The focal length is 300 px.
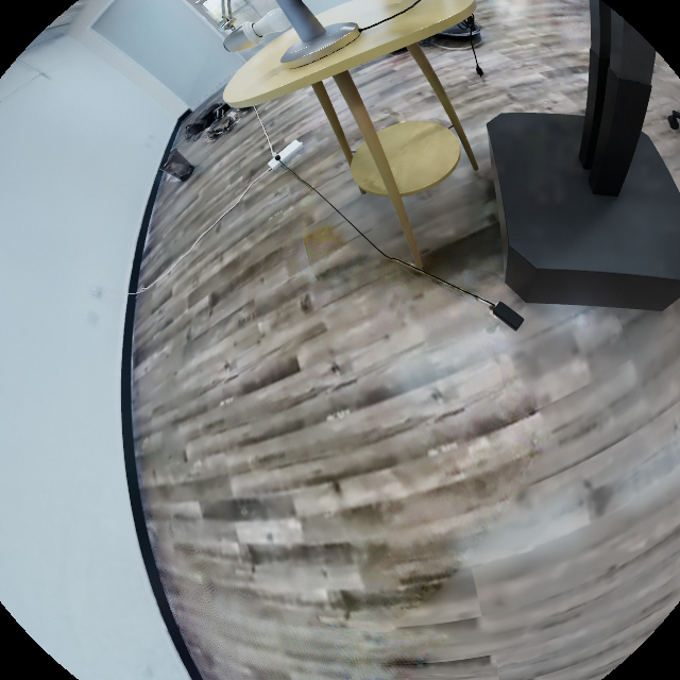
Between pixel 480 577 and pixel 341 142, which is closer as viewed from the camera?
pixel 480 577

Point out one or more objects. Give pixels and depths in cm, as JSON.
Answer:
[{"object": "black power adapter", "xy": [505, 317], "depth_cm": 75.3}]

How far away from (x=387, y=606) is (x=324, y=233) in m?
1.419

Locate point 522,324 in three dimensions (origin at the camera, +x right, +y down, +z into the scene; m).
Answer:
(0.531, -0.045, 0.749)

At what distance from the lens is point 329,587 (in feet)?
2.556

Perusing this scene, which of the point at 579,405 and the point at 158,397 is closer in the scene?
the point at 579,405

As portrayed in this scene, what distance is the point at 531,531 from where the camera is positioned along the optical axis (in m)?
0.579

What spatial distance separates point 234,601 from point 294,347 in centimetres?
122.4

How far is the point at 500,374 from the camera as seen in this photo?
0.747 metres

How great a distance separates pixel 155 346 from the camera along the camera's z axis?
1594 millimetres

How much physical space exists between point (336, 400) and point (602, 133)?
42.00 inches

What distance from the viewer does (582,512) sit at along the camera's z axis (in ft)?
1.713

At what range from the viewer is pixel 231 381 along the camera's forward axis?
3.942 ft

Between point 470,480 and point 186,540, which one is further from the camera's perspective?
point 186,540

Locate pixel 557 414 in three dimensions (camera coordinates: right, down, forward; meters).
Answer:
(0.597, 0.206, 0.642)

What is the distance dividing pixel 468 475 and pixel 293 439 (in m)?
0.592

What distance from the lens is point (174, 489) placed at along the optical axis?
1.231m

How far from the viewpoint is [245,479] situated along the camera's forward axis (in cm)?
104.4
